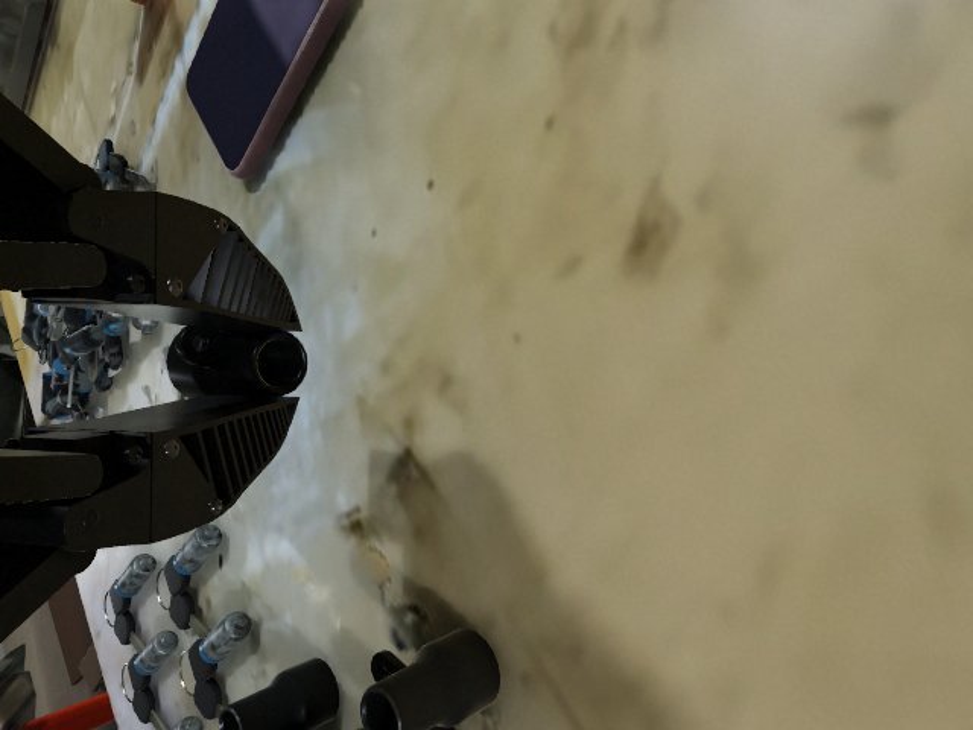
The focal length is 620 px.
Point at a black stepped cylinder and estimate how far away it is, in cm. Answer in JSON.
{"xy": [438, 671], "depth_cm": 19.5}
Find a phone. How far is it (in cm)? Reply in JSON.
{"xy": [237, 99], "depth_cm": 29.6}
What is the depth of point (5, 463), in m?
0.091
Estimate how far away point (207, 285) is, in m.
0.136
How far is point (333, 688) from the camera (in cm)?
25.9
